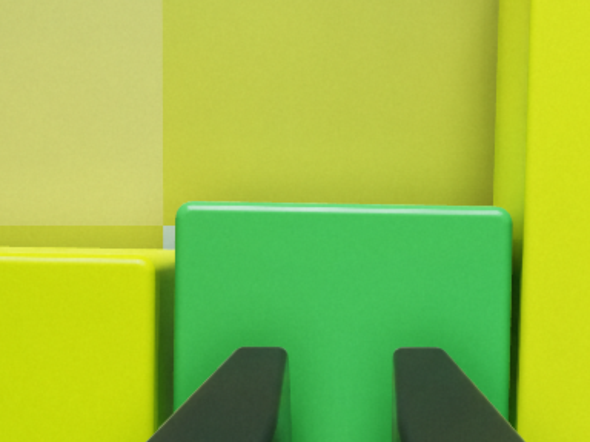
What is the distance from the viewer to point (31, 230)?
14.6 centimetres

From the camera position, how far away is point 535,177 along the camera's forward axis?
0.375 feet

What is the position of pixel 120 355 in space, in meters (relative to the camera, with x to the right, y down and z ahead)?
(-0.015, 0.012, 0.116)

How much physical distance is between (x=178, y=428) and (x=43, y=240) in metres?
0.057

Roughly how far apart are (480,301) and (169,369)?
1.20 inches

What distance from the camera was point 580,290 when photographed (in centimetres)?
11.4

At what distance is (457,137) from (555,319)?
35 millimetres

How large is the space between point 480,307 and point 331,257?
0.53 inches

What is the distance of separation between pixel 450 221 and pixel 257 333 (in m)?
0.019

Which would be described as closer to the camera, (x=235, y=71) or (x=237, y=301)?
(x=237, y=301)

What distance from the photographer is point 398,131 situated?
14.4 cm

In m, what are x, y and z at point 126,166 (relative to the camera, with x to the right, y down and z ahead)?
(-0.018, -0.006, 0.146)

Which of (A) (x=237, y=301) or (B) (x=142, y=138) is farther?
(B) (x=142, y=138)

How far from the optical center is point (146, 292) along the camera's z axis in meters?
0.116

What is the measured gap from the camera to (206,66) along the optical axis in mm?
145

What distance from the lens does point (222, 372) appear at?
0.337ft

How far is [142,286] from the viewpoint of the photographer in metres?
0.116

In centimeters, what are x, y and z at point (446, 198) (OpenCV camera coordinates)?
(1.6, -0.2, 14.4)

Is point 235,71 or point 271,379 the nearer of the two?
point 271,379

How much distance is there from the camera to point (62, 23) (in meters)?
0.146
